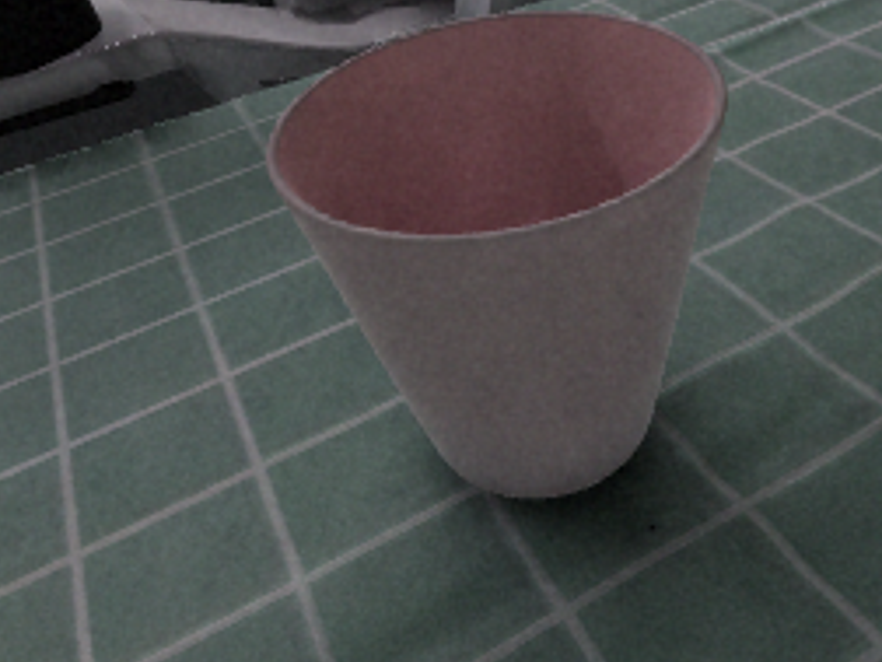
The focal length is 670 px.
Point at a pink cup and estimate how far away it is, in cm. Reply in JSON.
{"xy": [467, 281], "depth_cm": 9.5}
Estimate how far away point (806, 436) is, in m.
0.162
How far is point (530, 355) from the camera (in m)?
0.109
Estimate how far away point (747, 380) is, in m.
0.174
